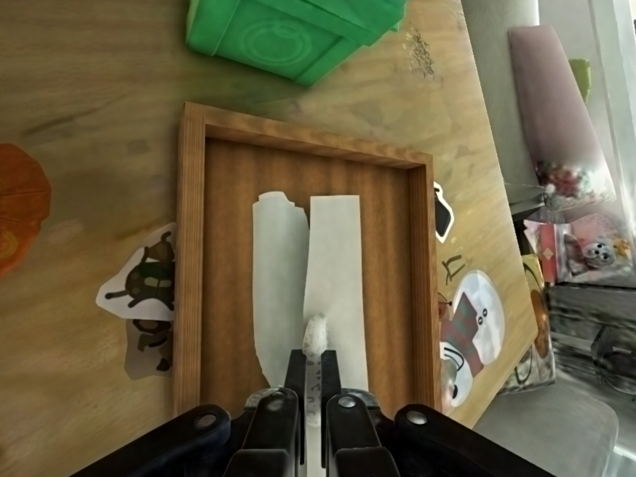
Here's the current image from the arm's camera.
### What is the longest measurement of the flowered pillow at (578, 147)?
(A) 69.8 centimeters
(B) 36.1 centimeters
A

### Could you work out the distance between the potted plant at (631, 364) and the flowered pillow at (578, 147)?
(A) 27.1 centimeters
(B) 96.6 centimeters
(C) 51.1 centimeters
B

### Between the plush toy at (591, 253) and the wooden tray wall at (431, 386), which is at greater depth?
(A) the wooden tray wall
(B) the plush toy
B

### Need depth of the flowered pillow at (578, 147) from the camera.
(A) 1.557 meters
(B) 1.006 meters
B

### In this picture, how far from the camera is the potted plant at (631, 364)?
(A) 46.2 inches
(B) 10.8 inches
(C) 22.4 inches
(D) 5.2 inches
A

